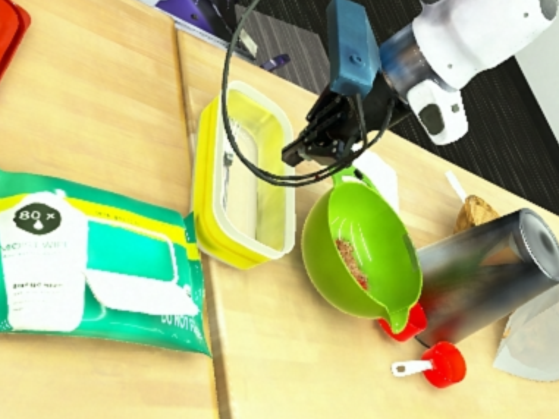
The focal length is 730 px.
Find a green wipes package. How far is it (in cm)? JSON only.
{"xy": [37, 286], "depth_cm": 61.3}
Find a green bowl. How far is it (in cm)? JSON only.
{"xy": [386, 236], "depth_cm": 103.8}
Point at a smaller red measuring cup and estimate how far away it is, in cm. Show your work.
Position in the image: (448, 365)
Endpoints: (423, 354), (438, 387)
Span in the image = √((438 − 423)² + (387 − 354)²) = 36 px
Physical span ≈ 5.0 cm
Distance = focal length × physical span / span in the image = 730 × 5.0 / 36 = 101.4 cm
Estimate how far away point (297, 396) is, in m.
0.838
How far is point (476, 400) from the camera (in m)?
1.126
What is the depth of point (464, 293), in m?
1.023
